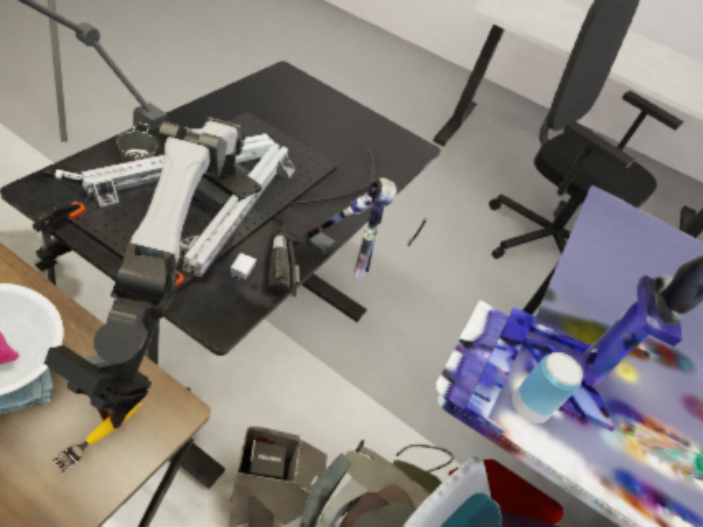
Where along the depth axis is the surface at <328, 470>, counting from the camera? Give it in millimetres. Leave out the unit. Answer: 1260
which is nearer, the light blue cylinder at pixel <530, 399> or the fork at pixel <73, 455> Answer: fork
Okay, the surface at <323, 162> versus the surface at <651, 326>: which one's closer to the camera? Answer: surface at <651, 326>
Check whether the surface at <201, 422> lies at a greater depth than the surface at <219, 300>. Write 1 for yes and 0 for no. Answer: 0
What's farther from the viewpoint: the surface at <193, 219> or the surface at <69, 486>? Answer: surface at <193, 219>
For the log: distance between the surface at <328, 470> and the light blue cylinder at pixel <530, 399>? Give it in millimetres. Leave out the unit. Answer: 474
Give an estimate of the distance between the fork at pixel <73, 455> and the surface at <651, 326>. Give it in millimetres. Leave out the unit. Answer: 936
